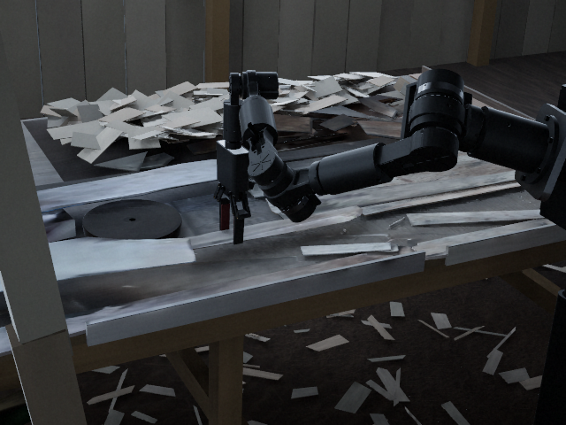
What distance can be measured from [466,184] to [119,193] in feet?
3.10

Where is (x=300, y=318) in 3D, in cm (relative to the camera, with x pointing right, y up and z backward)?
(3.9, -23.7, -211.5)

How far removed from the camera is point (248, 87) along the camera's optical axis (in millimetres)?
2006

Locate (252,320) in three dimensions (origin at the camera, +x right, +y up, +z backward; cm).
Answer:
(-6.7, -23.7, -205.7)

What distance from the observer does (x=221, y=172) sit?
2137mm

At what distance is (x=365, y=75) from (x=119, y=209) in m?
1.24

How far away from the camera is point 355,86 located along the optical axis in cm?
318.8

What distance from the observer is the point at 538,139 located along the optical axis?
164.7 centimetres

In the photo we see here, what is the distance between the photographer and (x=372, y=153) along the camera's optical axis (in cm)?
167.2

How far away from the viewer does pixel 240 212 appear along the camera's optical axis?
212.4 cm

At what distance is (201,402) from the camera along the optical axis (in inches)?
97.79

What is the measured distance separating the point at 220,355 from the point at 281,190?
1.655 ft

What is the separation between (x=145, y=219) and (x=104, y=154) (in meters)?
0.48

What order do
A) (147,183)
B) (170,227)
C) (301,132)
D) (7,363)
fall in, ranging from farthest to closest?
(301,132)
(147,183)
(170,227)
(7,363)

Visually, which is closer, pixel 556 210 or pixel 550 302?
pixel 556 210

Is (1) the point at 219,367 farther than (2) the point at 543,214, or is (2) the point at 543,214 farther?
(1) the point at 219,367

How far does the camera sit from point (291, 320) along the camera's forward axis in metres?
2.11
